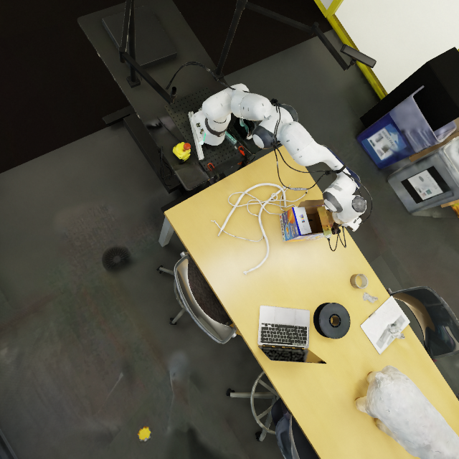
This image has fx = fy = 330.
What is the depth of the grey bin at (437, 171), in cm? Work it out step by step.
True size: about 47.5 cm
Opposite edges: (421, 156), (447, 202)
Apparent size = sqrt((447 - 421)^2 + (202 - 156)^2) = 53 px
Distance from the camera = focal length * true size / apparent size = 330 * 47.5 / 53 = 295.8 cm
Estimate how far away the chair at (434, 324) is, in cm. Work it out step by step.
True size: about 47.3 cm
Opposite edges: (410, 287), (454, 354)
Apparent size = sqrt((454 - 410)^2 + (354 - 287)^2) = 80 px
Distance from the camera = focal length * true size / apparent size = 330 * 47.3 / 80 = 195.1 cm
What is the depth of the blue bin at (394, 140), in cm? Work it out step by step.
True size: about 45.3 cm
Opposite edges: (390, 110), (421, 151)
Apparent size = sqrt((421 - 390)^2 + (151 - 110)^2) = 51 px
Distance from the camera = focal length * true size / apparent size = 330 * 45.3 / 51 = 293.1 cm
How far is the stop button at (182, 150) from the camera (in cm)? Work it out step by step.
True size: about 9.8 cm
Opposite edges: (176, 144), (189, 157)
Apparent size = sqrt((189 - 176)^2 + (157 - 144)^2) = 18 px
Distance from the camera = focal length * true size / apparent size = 330 * 9.8 / 18 = 179.7 cm
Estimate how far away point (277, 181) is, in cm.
205.4
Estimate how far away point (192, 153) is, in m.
1.943
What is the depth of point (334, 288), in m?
2.005
